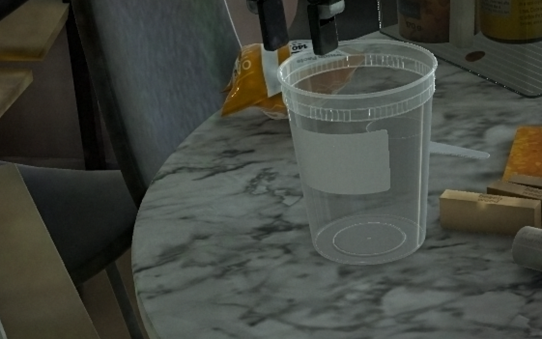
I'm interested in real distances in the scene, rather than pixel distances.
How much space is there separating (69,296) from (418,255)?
26.7 centimetres

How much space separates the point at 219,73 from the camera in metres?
2.225

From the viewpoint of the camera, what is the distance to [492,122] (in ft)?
4.895

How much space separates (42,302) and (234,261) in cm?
15.2

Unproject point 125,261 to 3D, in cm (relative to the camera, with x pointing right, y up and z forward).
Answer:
(-24.9, -15.7, 300.4)

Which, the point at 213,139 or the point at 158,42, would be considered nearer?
the point at 213,139

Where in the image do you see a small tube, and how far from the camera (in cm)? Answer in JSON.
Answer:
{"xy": [528, 245], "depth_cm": 122.3}

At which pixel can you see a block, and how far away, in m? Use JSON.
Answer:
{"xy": [497, 207], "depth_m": 1.284}

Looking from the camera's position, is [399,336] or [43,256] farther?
[43,256]

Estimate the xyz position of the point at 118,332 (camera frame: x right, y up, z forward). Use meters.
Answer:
(-0.241, -0.257, 2.772)

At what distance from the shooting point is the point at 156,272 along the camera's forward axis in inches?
50.63

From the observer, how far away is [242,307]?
122.5 cm

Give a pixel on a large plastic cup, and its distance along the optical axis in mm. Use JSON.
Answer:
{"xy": [349, 181], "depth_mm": 1232}

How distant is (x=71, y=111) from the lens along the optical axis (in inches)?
123.70

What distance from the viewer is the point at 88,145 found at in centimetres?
309.8

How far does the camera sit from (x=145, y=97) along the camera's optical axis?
6.593 ft

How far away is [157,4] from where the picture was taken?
2092 mm

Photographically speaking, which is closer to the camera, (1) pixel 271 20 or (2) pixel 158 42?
(1) pixel 271 20

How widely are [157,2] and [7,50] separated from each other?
3.119 ft

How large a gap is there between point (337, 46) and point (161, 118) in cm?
80.4
